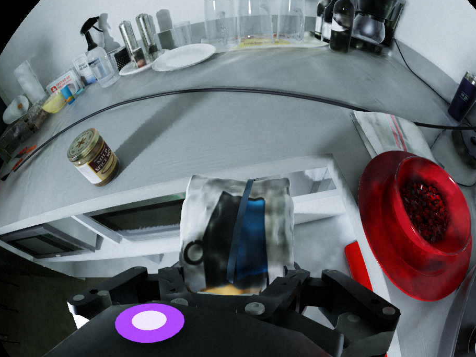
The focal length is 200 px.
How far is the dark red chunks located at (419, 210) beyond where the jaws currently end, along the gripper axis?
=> approx. 0.071 m
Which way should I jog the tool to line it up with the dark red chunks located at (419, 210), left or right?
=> right
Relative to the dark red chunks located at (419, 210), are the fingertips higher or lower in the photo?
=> lower
